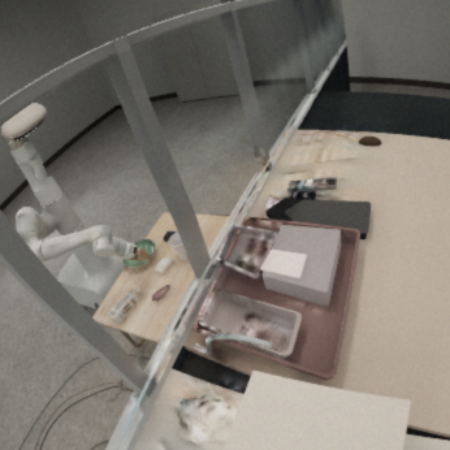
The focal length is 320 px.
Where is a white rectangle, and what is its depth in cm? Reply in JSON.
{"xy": [284, 264], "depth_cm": 87.7}
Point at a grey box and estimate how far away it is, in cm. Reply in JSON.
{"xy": [319, 280], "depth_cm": 82.6}
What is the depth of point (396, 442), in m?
0.419
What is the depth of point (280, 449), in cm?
45.1
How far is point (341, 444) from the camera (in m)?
0.438
